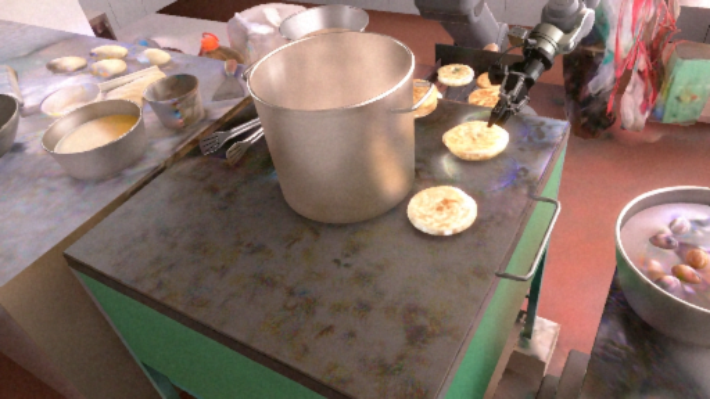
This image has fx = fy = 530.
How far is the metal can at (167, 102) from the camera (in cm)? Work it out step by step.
True size ≈ 12.4 cm
Edge pixels: (149, 106), (200, 97)
Apparent size = √((200 - 149)² + (106 - 97)²) = 52 px
Distance = focal length × true size / apparent size = 530 × 12.4 / 52 = 126.4 cm
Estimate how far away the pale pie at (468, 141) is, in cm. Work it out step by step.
True size ≈ 12.7 cm
Edge pixels: (443, 141), (507, 141)
Apparent size = 507 - 443 = 64 px
Distance = focal length × true size / apparent size = 530 × 12.7 / 64 = 105.2 cm
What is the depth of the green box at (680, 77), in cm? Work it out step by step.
True size ≈ 34.3 cm
Edge pixels: (677, 123), (683, 40)
Apparent size = √((683 - 677)² + (123 - 40)²) = 83 px
Distance = focal length × true size / apparent size = 530 × 34.3 / 83 = 219.0 cm
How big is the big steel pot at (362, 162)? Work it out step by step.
True size ≈ 37.0 cm
Edge pixels: (321, 33), (384, 212)
Apparent size = √((384 - 321)² + (212 - 33)²) = 190 px
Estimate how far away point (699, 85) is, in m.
2.14
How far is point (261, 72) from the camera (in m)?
0.97
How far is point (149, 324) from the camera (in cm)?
100.6
